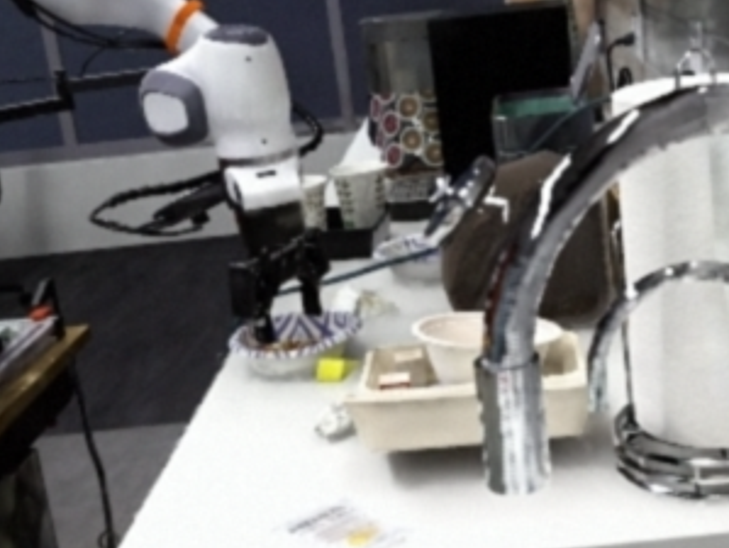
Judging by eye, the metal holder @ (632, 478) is 1.0 m from the camera.
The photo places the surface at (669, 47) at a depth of 1.8 m.
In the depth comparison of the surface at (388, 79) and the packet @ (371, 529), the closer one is the packet @ (371, 529).
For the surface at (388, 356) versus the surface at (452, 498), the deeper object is the surface at (388, 356).
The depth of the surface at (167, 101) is 1.4 m.
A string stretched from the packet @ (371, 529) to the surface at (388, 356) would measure 0.4 m.
